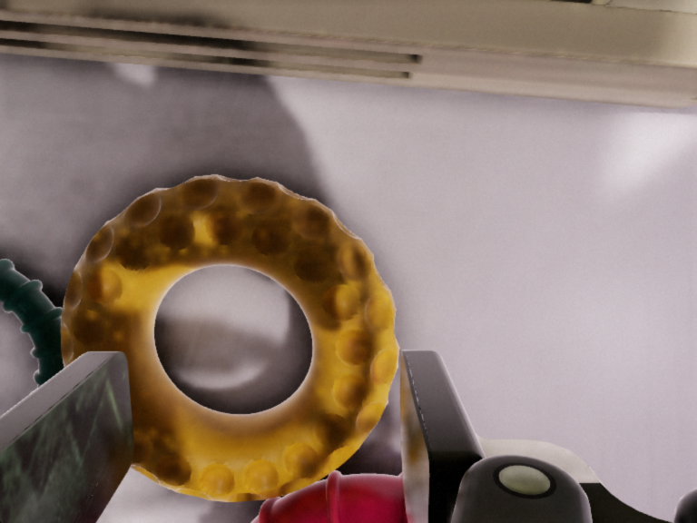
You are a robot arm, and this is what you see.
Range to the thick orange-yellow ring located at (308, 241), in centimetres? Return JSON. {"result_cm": 13}
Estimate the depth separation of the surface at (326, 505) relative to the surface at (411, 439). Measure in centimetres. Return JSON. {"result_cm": 7}
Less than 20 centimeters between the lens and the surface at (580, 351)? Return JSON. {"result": true}
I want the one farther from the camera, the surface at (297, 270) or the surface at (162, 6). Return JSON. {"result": "surface at (297, 270)"}
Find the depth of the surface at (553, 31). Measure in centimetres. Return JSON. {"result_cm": 9}
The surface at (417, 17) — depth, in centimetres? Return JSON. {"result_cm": 9}
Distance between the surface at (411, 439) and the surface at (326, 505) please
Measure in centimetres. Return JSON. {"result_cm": 8}
